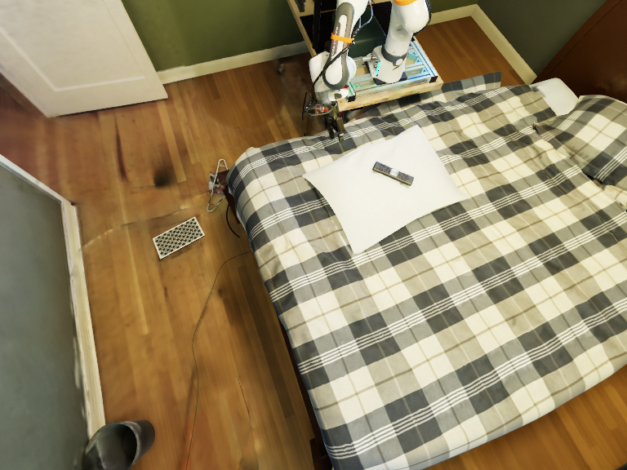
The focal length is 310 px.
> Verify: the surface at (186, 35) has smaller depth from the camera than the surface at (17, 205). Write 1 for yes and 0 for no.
0
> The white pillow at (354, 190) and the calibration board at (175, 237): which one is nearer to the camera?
the white pillow
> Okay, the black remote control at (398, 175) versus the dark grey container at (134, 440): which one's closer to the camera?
the black remote control
